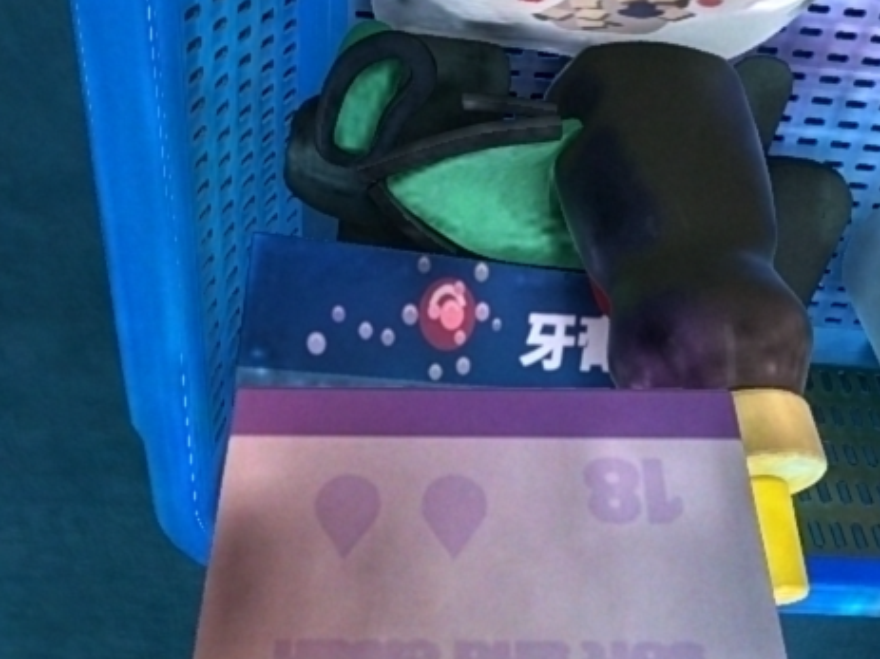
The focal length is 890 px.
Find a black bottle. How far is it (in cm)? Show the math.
Pixel: (671, 160)
Edges: (579, 254), (773, 199)
Span in the image = √((773 − 579)² + (254 − 199)²) = 202 px
True span ≈ 5.7 cm
Depth = focal length × true span ÷ span in the image = 890 × 5.7 ÷ 202 = 25.1 cm
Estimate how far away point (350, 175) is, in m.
0.275
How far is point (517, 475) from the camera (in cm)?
11.1
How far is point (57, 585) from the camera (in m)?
0.445
